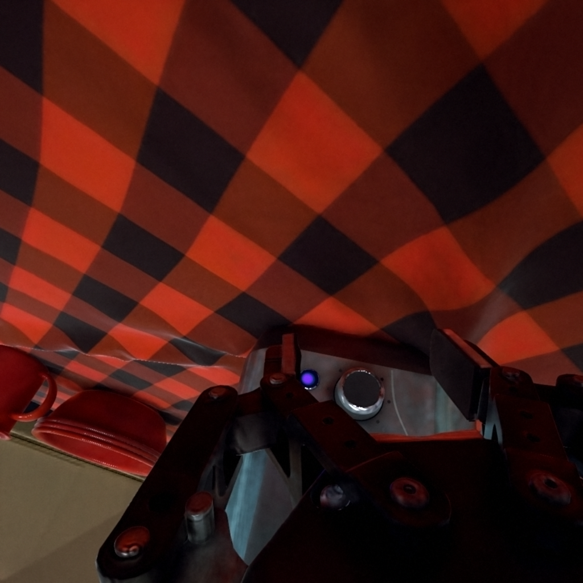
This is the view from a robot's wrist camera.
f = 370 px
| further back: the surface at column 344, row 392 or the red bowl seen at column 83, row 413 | The red bowl seen at column 83, row 413. |
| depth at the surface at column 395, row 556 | 6 cm. |
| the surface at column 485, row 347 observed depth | 21 cm. |
